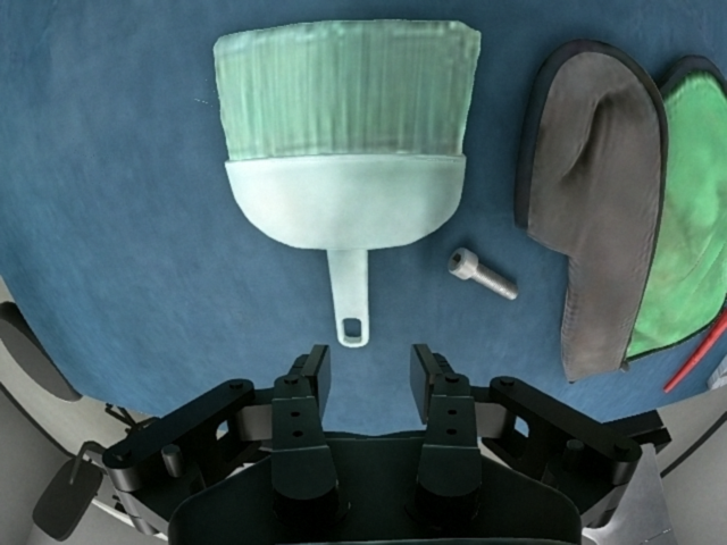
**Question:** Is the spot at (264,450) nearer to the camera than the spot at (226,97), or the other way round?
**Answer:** The spot at (226,97)

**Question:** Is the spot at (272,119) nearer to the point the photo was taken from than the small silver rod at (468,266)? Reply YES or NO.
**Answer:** YES

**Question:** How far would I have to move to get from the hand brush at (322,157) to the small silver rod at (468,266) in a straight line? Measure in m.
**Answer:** 0.094 m

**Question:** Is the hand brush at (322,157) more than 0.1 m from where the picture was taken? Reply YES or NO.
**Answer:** YES

